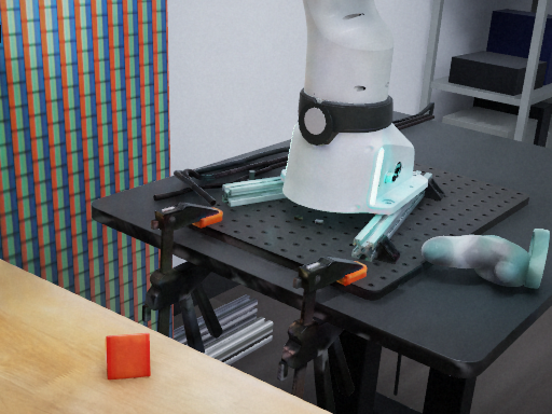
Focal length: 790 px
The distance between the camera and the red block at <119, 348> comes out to 2 ft.
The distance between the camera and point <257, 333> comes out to 7 ft.
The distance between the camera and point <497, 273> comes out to 3 ft.
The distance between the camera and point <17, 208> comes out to 5 ft.
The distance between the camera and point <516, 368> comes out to 7 ft.
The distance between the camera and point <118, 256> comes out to 6 ft.
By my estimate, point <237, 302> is 7 ft from the camera.
